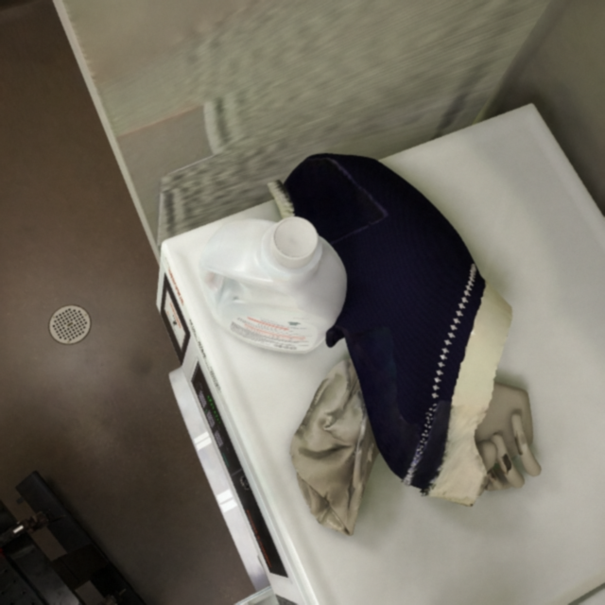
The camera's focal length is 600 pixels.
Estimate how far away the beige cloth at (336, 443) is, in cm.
79.3
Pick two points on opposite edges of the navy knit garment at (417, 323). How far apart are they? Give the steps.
Real span ≈ 41.6 cm
Endpoints: (334, 154), (473, 435)
Span in the image = √((473 − 334)² + (435 − 154)²) = 313 px
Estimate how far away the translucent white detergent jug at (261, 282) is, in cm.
67.9
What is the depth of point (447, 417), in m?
0.728
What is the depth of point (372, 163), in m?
0.897
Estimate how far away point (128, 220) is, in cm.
207.7
